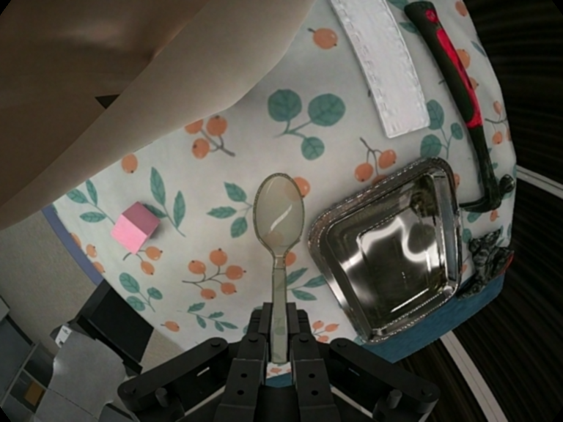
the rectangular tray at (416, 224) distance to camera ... 25.6 centimeters
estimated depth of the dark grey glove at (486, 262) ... 28.0 centimeters
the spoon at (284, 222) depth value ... 14.9 centimeters
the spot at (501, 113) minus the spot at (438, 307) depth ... -10.6 centimeters
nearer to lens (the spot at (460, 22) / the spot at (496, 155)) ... The spot at (460, 22)
